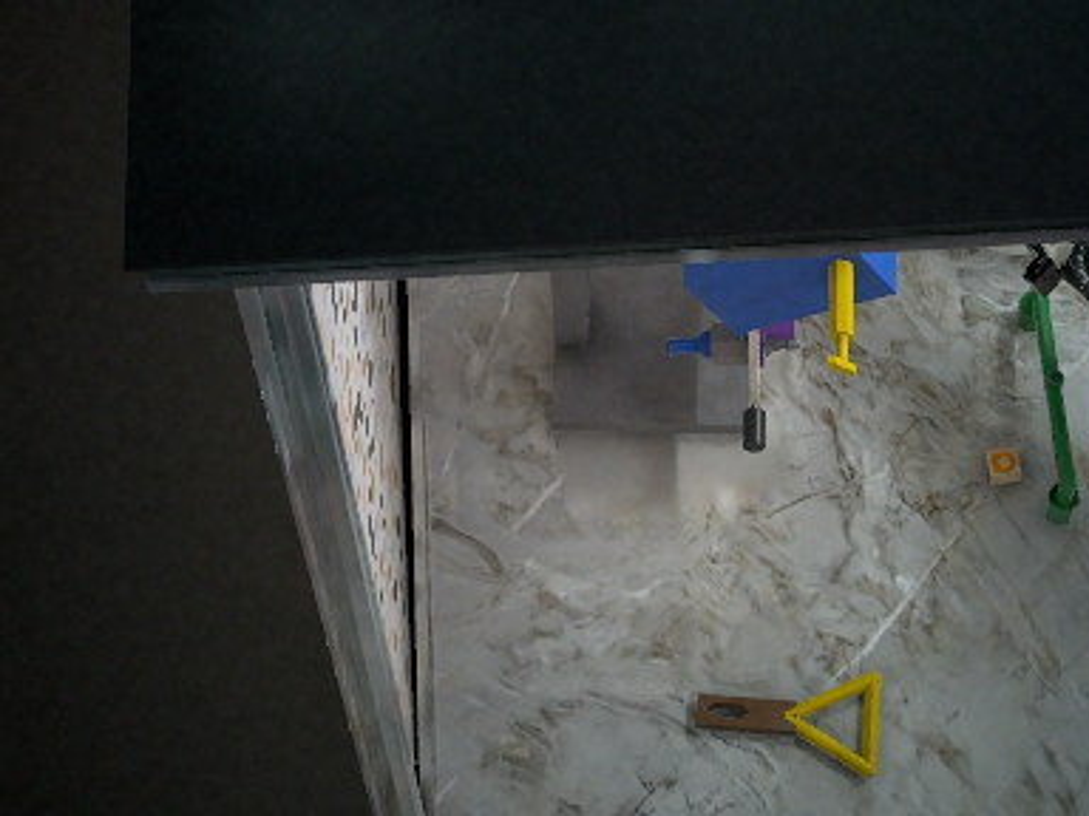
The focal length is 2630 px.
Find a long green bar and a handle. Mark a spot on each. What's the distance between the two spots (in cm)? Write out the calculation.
Long green bar: at (1053, 511), depth ~ 235.1 cm
Handle: at (769, 721), depth ~ 225.8 cm
Difference across the image ~ 31.0 cm
Depth difference = 235.1 - 225.8 = 9.3 cm
Distance = sqrt(difference across the image**2 + depth difference**2) = sqrt(31.0**2 + 9.3**2) = 32.4 cm
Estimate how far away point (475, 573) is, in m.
2.329
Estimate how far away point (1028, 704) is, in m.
2.287
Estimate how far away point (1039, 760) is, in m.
2.262
